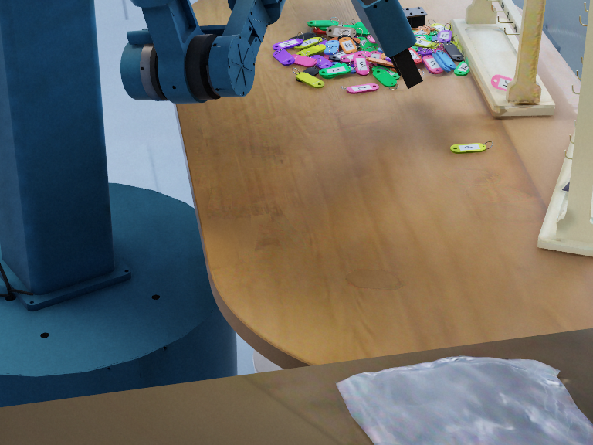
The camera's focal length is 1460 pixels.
> Looking at this photo, what's the depth of pixel (28, 325)?
around 2.20 m
> What's the camera's distance to pixel (493, 83)?
around 2.11 m
> Out of pixel (271, 17) and pixel (171, 287), which is closer in?
pixel (271, 17)
> i need the depth for pixel (59, 59)
around 2.08 m
